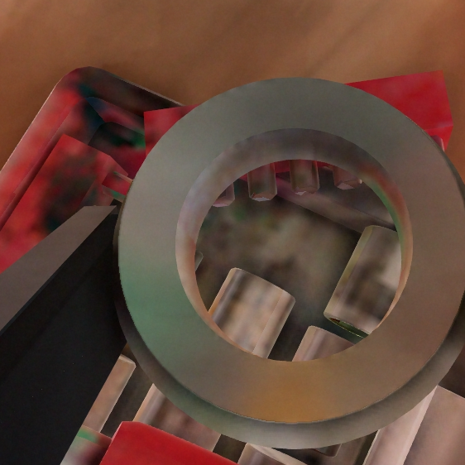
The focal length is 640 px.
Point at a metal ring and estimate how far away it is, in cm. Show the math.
Location: (401, 339)
Opposite edges: (196, 421), (396, 109)
Span in the image = √((396 − 196)² + (421 − 109)²) = 371 px
Physical span ≈ 3.8 cm
Distance = focal length × physical span / span in the image = 640 × 3.8 / 371 = 6.6 cm
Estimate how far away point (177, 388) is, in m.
0.067
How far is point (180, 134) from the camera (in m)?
0.064
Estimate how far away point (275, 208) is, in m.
0.155
